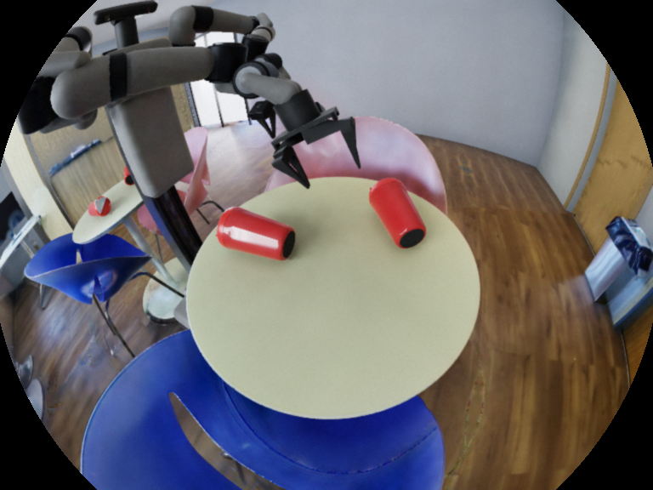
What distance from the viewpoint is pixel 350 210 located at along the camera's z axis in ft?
1.754

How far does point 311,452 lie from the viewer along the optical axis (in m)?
0.396

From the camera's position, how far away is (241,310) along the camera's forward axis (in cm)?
36.1

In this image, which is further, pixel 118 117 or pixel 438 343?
pixel 118 117

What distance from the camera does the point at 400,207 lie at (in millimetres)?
412

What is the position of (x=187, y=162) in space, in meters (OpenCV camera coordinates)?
(-0.398, -0.235, 0.550)

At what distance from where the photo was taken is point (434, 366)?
0.271 meters

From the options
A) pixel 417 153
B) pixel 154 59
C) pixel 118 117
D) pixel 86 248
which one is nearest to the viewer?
pixel 154 59

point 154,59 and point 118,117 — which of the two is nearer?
point 154,59

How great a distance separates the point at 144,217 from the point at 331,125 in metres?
1.401

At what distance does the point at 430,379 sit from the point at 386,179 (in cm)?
37.7

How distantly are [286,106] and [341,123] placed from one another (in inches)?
3.10

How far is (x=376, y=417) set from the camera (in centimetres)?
43.7

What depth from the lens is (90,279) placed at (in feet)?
1.806

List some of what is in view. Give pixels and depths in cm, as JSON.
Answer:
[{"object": "red tumbler", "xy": [399, 210], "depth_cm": 41.0}, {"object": "blue chair", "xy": [101, 272], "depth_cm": 58.5}]

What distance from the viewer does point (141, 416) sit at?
245 mm

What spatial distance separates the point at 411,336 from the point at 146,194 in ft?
2.306

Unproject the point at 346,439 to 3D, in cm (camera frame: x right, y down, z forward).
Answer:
(4.7, 46.1, 41.2)
